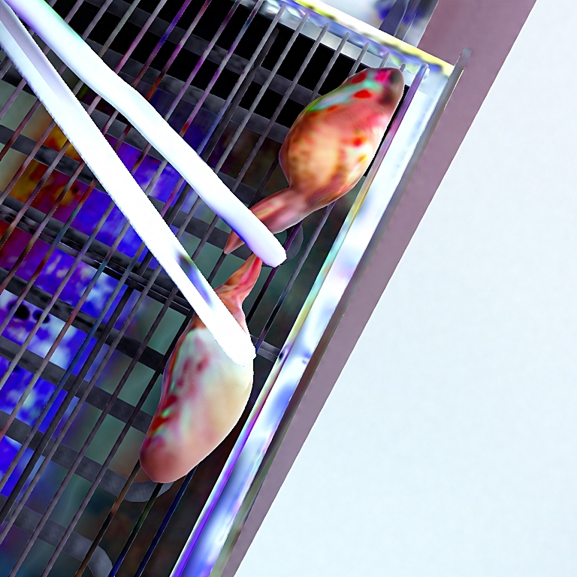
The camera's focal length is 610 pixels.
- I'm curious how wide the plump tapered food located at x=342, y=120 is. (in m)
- 0.057m
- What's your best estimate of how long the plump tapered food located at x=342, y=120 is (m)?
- 0.126m
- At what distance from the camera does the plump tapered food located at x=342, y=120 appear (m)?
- 0.392m
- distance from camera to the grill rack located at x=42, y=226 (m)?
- 0.403m
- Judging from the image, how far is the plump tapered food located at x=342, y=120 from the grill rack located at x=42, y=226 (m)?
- 0.209m
